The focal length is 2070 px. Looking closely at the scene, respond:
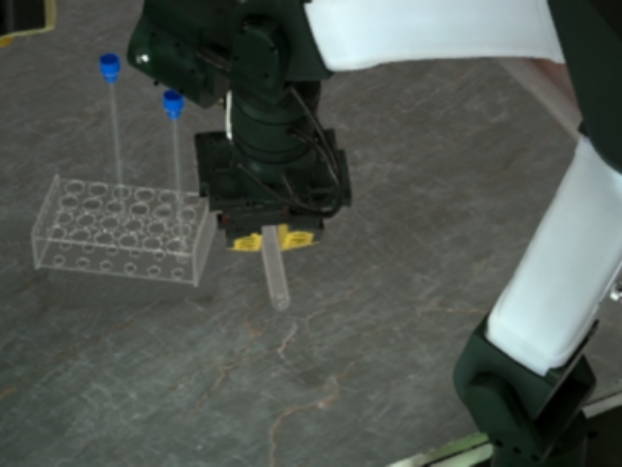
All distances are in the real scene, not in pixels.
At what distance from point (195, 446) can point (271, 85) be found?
327 mm

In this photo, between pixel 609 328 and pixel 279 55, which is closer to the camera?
pixel 279 55

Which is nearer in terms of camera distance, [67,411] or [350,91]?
[67,411]

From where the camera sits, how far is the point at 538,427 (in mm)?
1356

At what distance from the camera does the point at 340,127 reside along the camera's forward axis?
1.76m

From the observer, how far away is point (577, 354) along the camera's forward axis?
52.34 inches

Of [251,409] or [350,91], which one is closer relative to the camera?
[251,409]

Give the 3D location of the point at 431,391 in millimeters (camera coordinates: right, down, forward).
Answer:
(89, 116, 1520)

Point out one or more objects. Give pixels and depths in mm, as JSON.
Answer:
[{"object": "clear test tube rack", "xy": [102, 221], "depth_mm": 1660}]

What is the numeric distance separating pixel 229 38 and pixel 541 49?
23.4 centimetres

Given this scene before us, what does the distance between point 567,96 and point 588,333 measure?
604 millimetres

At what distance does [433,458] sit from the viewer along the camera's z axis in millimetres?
1481

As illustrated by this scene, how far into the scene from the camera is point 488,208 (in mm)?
1681

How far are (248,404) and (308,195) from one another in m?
0.19

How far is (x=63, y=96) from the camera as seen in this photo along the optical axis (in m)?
1.80

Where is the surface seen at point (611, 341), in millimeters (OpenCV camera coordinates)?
(227, 81, 1561)

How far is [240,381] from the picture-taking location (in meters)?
1.53

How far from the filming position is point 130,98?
179.6cm
